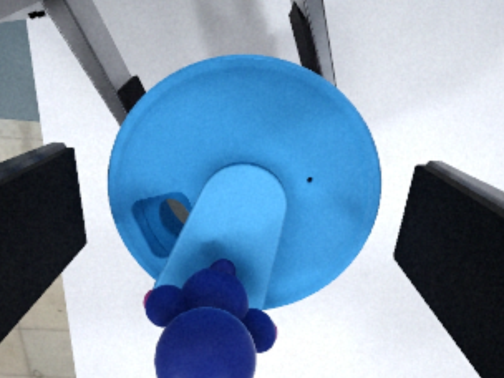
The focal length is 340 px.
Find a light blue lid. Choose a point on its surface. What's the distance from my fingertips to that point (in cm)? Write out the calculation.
Where the fingertips would meet: at (243, 205), depth: about 9.4 cm
Light blue lid: at (252, 199), depth: about 9.5 cm
Ahead = object depth - fingertip depth = 9.5 - 9.4 = 0.1 cm
Right of the fingertips: about 0.3 cm
Down from the fingertips: about -0.1 cm
Distance = sqrt(ahead^2 + right^2 + down^2) = sqrt(0.1^2 + 0.3^2 + (-0.1)^2) = 0.3 cm
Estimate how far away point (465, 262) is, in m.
0.067
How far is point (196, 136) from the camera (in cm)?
9.3
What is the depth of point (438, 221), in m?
0.077
